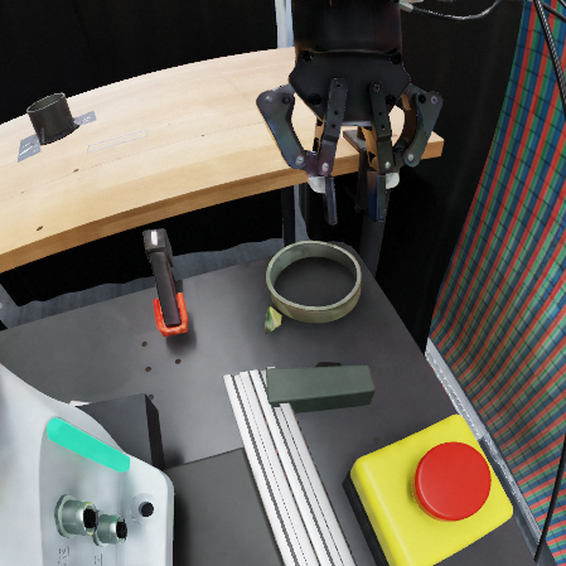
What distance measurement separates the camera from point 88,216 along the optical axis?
16.21 inches

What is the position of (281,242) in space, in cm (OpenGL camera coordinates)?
(-0.5, 17.2, -163.6)

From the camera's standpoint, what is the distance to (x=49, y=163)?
1.716 feet

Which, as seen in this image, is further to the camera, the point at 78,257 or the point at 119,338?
the point at 78,257

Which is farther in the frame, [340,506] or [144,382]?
[144,382]

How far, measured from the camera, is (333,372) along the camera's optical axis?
0.856ft

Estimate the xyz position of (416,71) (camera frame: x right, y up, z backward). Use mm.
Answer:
(220, 344, -537)

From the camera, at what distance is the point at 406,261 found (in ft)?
2.571

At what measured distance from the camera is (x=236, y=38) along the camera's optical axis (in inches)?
39.94

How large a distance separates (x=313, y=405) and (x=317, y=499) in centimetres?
6.9

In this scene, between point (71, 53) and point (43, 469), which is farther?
point (71, 53)

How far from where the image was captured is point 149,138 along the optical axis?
53.9 cm

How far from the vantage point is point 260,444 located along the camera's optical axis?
9.39 inches

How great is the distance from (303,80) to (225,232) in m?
1.341

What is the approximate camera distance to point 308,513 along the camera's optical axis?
0.202 m

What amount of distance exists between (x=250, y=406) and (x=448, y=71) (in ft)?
1.723

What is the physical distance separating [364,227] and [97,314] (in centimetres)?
47.6
